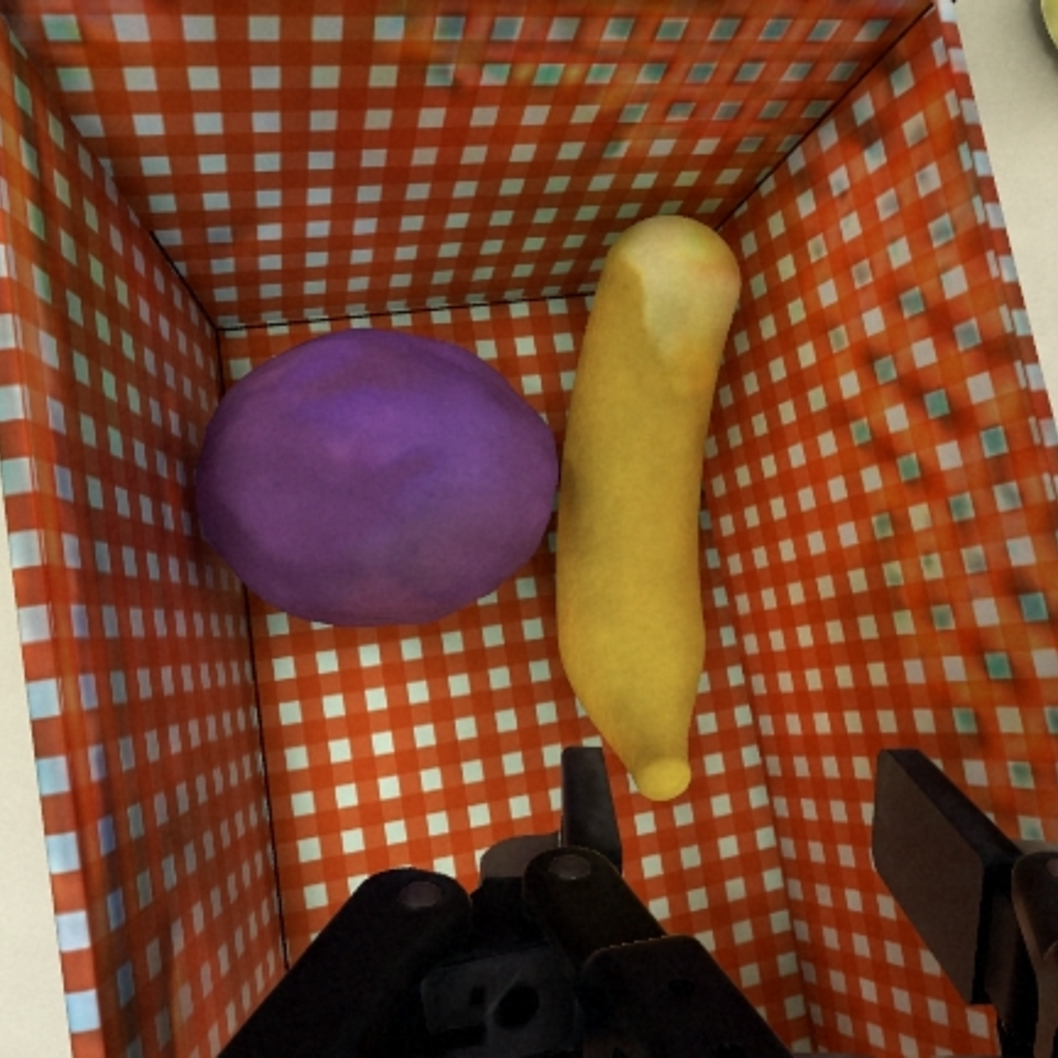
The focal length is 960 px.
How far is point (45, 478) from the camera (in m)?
0.14
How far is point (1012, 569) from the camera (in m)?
0.18
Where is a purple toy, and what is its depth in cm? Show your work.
Pixel: (410, 437)
Endpoints: (196, 477), (558, 477)
Size in pixels = 558 - 196 = 362 px
Physical size: about 7.5 cm
Distance = focal length * physical size / size in pixels = 960 * 7.5 / 362 = 19.9 cm
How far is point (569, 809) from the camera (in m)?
0.14
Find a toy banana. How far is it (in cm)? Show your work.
Pixel: (623, 679)
Endpoints: (614, 749), (667, 215)
Size in pixels = sqrt((667 - 614)^2 + (749 - 215)^2) = 537 px
Physical size: about 12.0 cm
Distance = focal length * physical size / size in pixels = 960 * 12.0 / 537 = 21.5 cm
